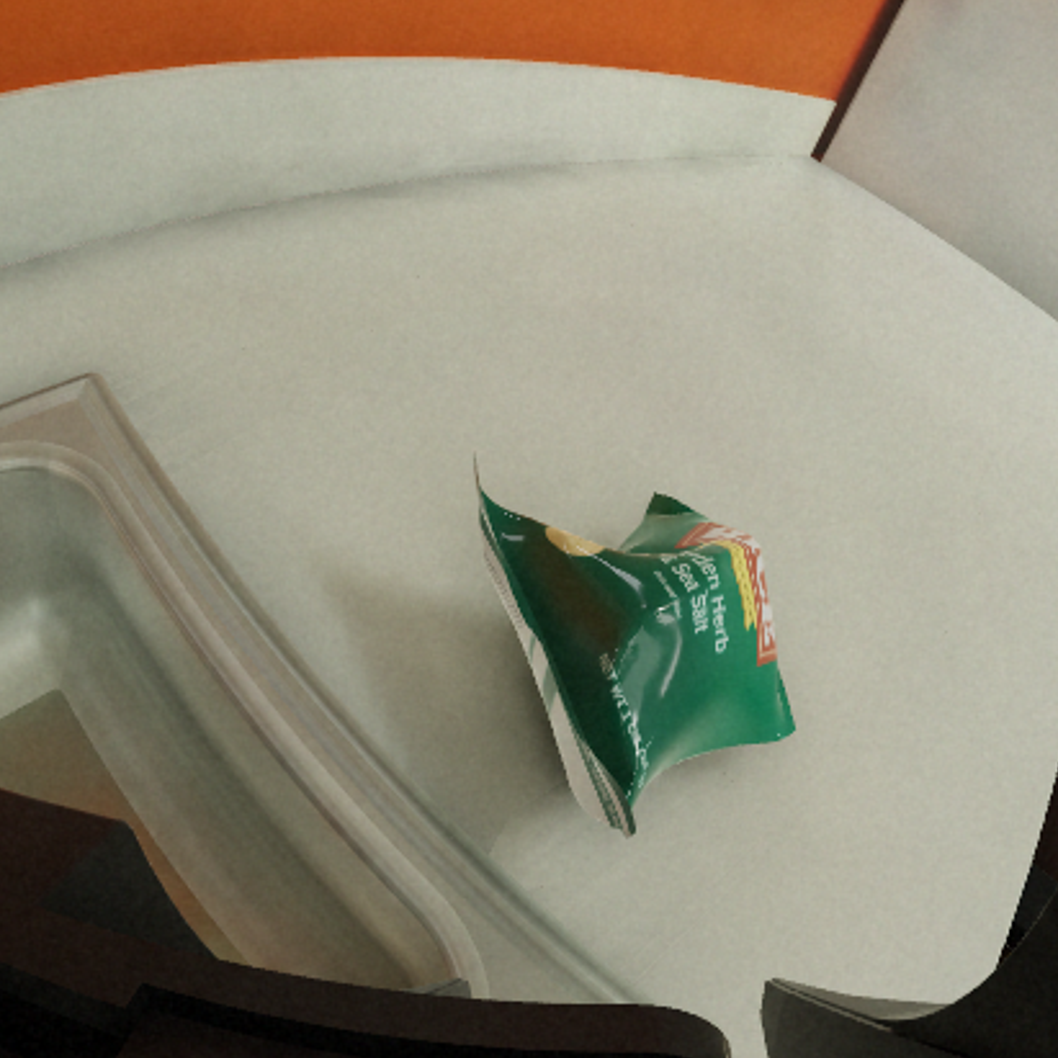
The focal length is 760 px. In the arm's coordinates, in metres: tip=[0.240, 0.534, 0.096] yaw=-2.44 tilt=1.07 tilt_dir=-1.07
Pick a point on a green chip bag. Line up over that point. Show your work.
Green chip bag: at (626, 657)
Spot straight below the gripper: (512, 1041)
Gap right in the image: about 0.011 m
Gap up in the image: about 0.102 m
Image right, in the arm's axes = (cos(yaw), sin(yaw)) = (cos(-2.44), sin(-2.44)) = (-0.764, -0.645)
Image up, in the arm's axes = (-sin(yaw), cos(yaw)) = (0.645, -0.764)
Move = gap right * image right + gap up * image up = 0.011 * (-0.764, -0.645) + 0.102 * (0.645, -0.764) = (0.057, -0.085) m
Target = tip + move = (0.240, 0.534) + (0.057, -0.085) = (0.297, 0.449) m
Distance to move = sqrt(0.057^2 + (-0.085)^2) = 0.102 m
Lined up to begin with (within 0.02 m)? 0.102 >= 0.02, so no
